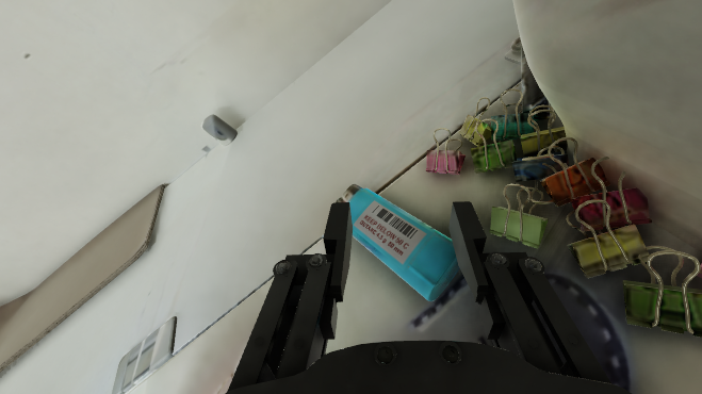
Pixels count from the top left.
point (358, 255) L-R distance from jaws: left: 0.020 m
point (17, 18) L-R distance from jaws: left: 0.301 m
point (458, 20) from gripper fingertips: 0.199 m
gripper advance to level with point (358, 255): 0.015 m
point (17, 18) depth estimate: 0.243 m
